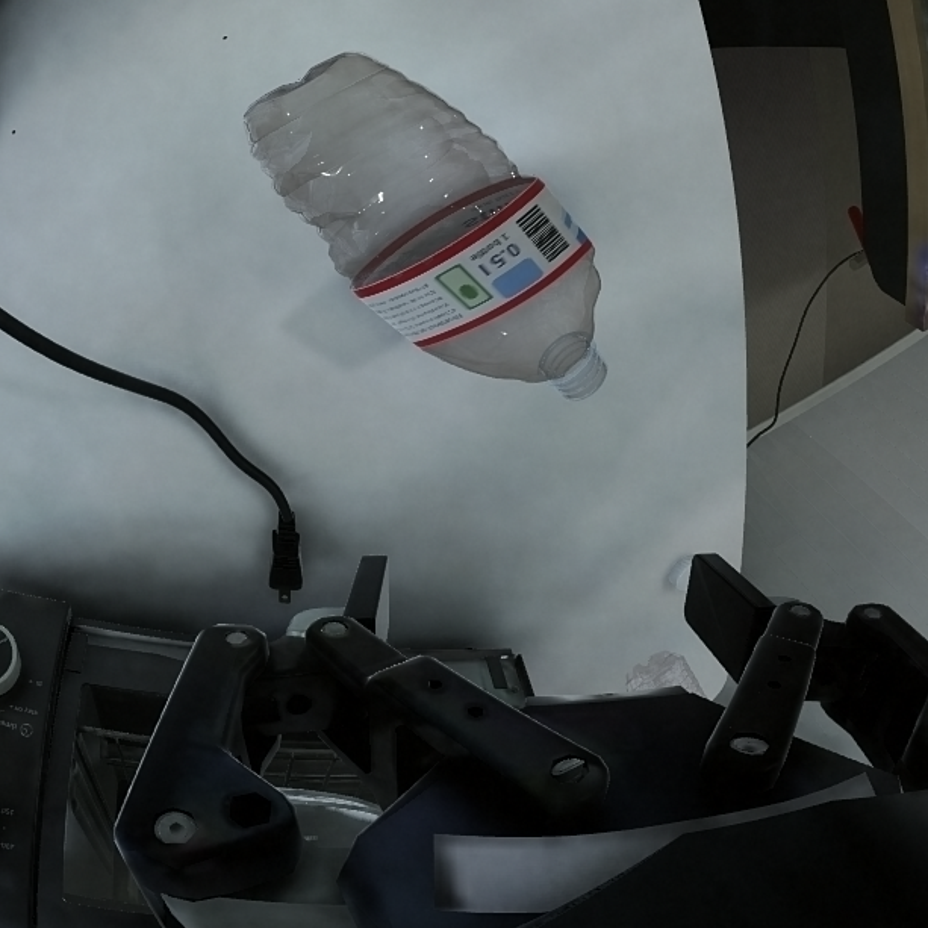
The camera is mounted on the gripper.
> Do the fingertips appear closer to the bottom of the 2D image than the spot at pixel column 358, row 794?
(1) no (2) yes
(1)
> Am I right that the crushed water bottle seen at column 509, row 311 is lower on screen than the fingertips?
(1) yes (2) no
(2)
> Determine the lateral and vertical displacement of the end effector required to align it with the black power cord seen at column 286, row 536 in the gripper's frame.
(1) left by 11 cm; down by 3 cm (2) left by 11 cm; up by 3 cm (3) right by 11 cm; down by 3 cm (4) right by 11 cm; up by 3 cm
(1)
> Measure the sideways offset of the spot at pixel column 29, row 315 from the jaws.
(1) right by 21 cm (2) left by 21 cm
(2)
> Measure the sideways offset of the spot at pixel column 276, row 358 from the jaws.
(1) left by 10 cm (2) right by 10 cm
(1)
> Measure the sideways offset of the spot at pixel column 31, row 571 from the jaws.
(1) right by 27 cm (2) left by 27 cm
(2)
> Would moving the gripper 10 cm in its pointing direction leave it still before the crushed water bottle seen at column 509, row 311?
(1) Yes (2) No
(2)
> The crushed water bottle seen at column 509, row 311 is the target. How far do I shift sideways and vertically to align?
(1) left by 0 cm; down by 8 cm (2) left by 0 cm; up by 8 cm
(2)
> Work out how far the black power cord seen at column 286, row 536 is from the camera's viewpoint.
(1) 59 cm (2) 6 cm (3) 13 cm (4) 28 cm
(4)
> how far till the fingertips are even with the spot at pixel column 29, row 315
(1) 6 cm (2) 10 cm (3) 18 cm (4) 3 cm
(1)
